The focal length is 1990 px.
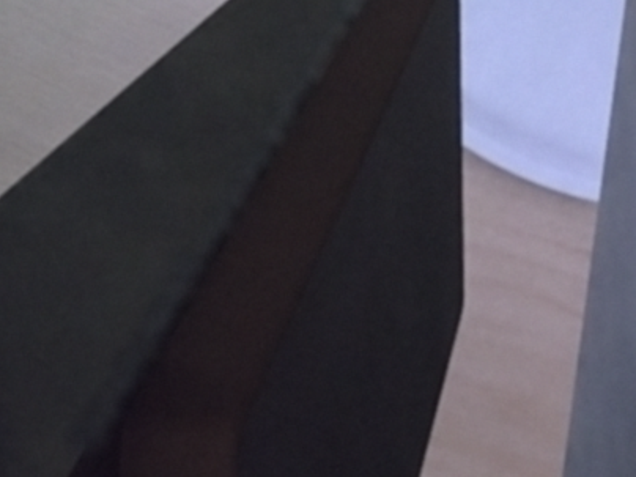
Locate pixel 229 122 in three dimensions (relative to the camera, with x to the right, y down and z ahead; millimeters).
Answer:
(-3, -4, 71)

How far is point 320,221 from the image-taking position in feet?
0.211

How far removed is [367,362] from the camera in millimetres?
73

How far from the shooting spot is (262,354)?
5.5 centimetres

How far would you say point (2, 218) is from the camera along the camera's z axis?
0.063 m

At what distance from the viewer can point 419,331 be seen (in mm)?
87

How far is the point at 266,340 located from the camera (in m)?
0.056

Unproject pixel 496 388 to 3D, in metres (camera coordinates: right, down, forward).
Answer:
(0.051, 0.043, 0.571)

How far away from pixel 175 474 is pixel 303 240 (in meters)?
0.013

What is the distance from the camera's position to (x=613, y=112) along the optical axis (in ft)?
0.842

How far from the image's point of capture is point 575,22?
51.6 centimetres

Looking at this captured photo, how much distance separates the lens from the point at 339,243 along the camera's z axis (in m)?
0.066

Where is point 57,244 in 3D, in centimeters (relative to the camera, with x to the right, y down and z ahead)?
(-0.8, 0.0, 6.1)
